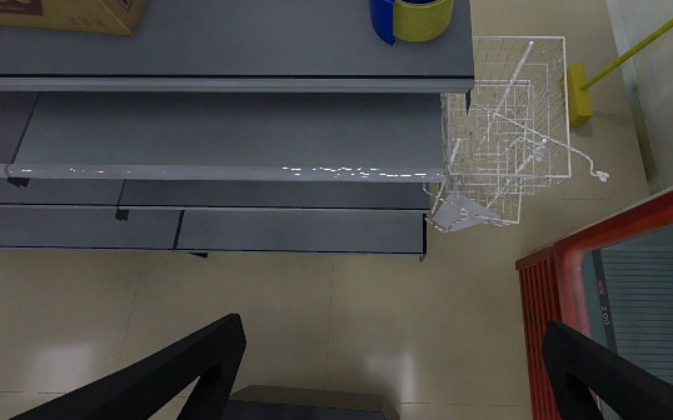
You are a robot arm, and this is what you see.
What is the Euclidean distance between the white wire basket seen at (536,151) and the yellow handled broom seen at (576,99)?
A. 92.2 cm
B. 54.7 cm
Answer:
A
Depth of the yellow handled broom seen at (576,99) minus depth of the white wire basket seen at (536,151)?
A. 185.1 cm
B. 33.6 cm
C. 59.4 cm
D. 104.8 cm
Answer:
C
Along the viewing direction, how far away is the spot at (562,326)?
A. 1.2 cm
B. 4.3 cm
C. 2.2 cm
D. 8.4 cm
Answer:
D
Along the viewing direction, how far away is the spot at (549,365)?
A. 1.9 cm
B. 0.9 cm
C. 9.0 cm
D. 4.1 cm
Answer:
C
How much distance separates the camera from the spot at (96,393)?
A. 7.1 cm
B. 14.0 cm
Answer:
A
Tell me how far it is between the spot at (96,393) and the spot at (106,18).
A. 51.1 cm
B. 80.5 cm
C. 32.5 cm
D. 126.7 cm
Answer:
A
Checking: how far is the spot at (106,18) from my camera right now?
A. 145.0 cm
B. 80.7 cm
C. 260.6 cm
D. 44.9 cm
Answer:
D
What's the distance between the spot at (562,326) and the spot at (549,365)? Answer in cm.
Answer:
1.5 cm
